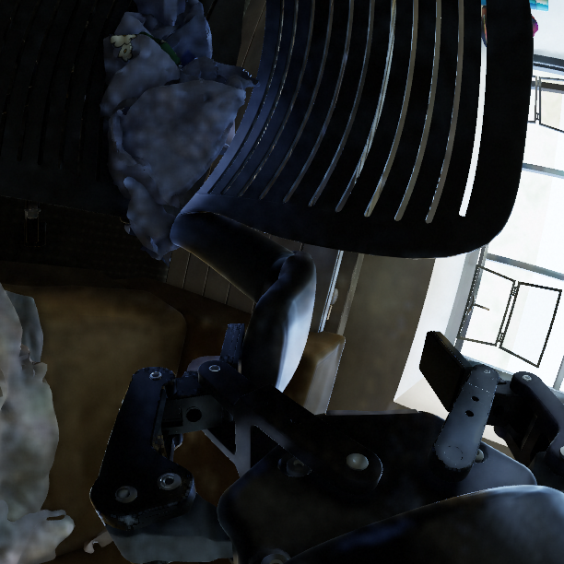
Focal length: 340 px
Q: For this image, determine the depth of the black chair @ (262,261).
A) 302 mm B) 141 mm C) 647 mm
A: A) 302 mm
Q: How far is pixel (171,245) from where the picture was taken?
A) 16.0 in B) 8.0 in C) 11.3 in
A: A) 16.0 in
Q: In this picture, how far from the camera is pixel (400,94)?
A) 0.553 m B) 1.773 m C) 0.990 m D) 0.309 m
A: D) 0.309 m
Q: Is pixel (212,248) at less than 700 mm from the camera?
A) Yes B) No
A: A) Yes
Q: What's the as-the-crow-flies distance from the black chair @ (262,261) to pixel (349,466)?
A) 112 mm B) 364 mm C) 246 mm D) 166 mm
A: C) 246 mm
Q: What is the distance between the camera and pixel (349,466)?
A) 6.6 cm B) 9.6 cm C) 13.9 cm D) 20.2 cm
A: A) 6.6 cm
